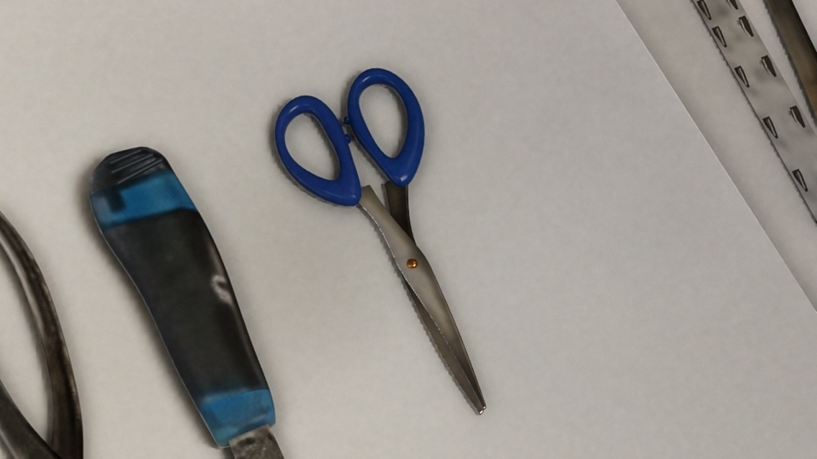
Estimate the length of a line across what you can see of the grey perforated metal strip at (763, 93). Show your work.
True span ≈ 2.0 cm
Edge pixels: (748, 102), (785, 82)
Span in pixels = √((785 − 748)² + (102 − 82)²) = 42 px
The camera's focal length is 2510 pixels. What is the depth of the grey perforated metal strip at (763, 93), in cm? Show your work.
Depth = focal length × true span ÷ span in pixels = 2510 × 2.0 ÷ 42 = 119.5 cm
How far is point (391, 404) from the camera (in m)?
1.06
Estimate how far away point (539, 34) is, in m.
1.14
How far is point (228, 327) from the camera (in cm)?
106.5
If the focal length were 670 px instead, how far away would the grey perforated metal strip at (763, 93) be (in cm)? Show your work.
Depth = focal length × true span ÷ span in pixels = 670 × 2.0 ÷ 42 = 31.9 cm
